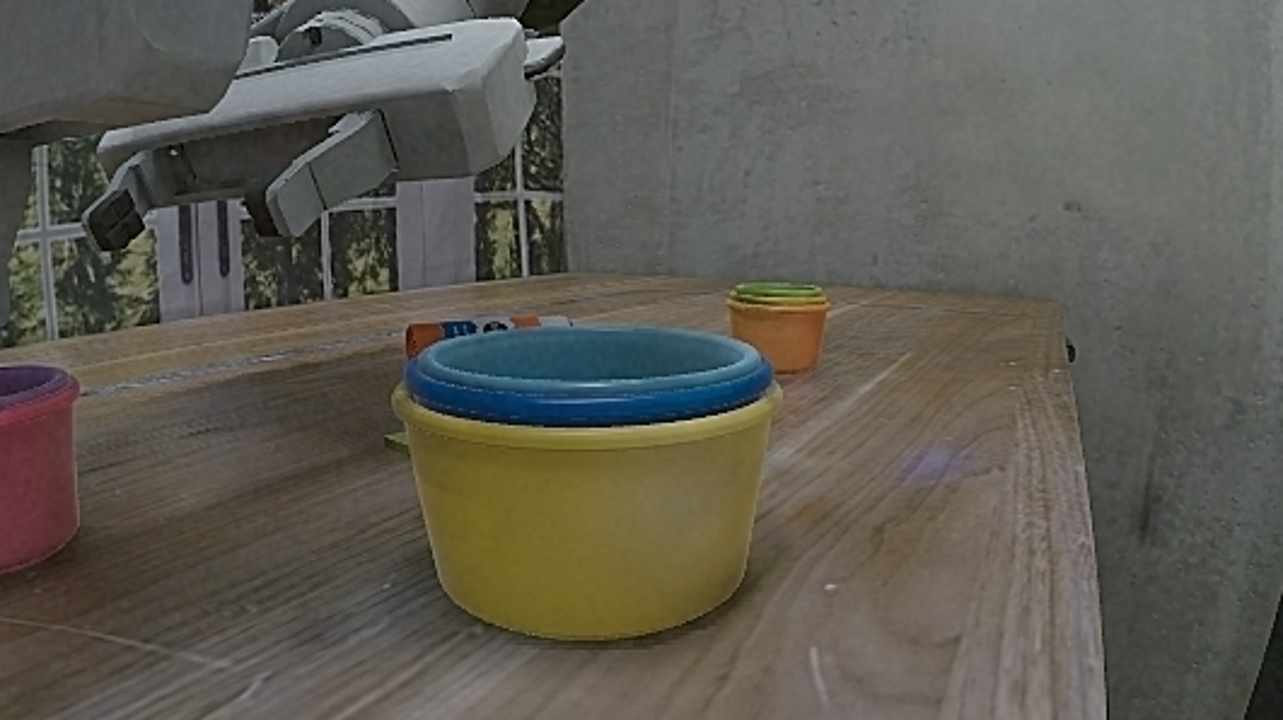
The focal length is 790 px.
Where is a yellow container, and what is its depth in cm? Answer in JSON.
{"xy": [651, 527], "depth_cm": 14.6}
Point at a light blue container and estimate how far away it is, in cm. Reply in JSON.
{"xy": [469, 356], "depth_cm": 18.9}
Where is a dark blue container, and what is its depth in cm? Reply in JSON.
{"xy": [728, 397], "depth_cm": 15.1}
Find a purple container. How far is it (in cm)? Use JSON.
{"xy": [3, 390], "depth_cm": 16.9}
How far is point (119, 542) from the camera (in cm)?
17.2
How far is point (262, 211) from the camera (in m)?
0.20
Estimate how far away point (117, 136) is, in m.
0.25
